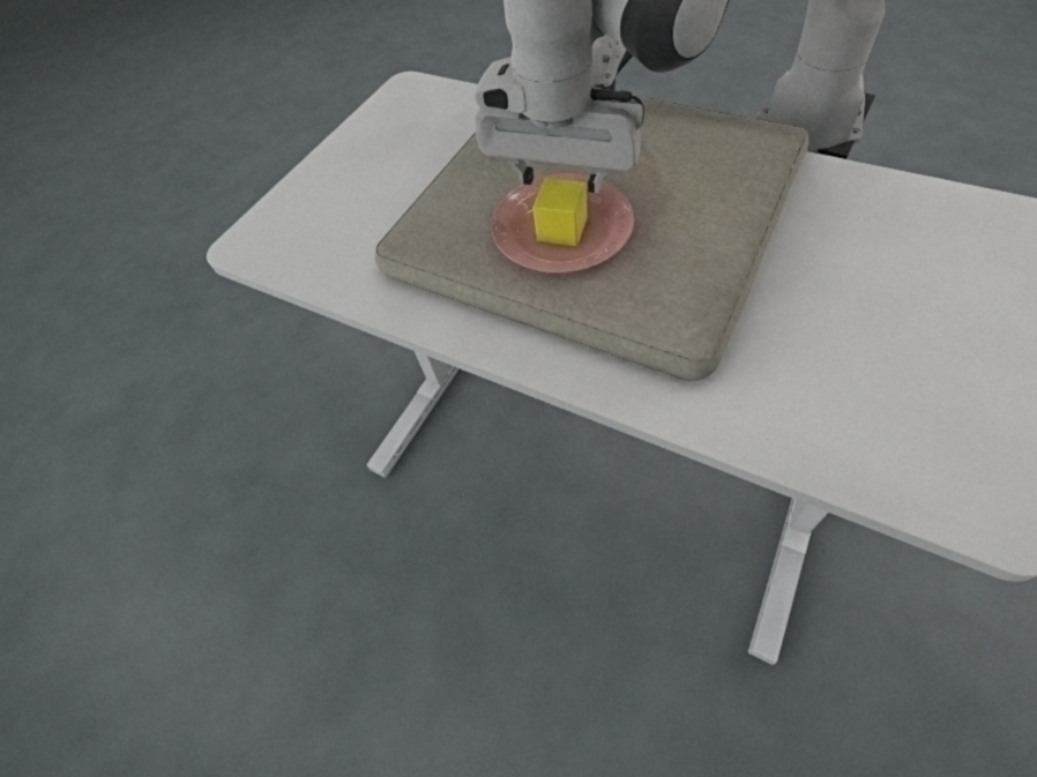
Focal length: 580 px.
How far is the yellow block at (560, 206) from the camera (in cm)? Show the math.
Physical size ~ 8.5 cm
Opposite edges: (556, 243), (563, 180)
Size in pixels = sqrt((563 - 556)**2 + (243 - 180)**2) = 63 px
Distance = focal length * physical size / size in pixels = 580 * 8.5 / 63 = 78.3 cm
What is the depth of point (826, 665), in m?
1.176
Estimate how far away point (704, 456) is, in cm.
68.2
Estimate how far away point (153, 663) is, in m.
1.295
